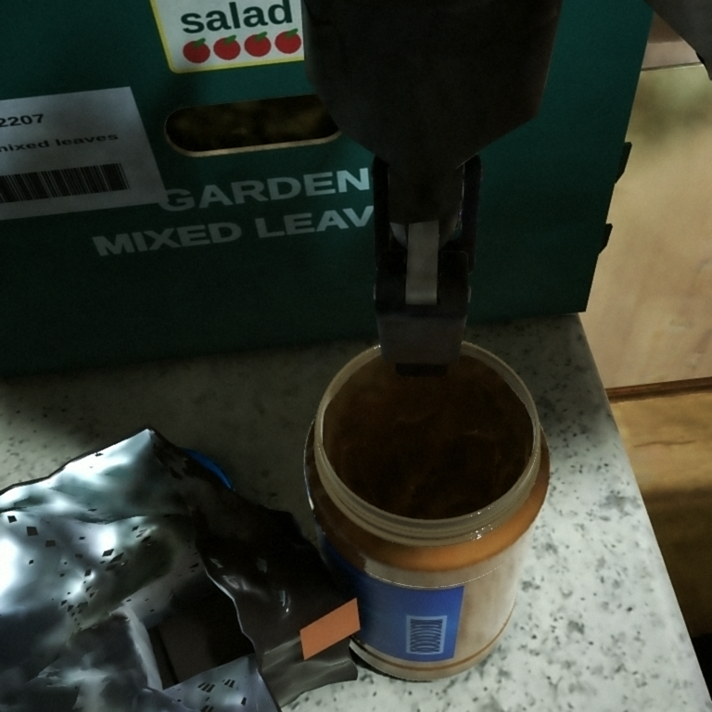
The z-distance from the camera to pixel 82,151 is 431 mm.
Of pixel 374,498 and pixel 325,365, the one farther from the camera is pixel 325,365.
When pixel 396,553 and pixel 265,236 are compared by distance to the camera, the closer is pixel 396,553.
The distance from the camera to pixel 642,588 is 466 mm.
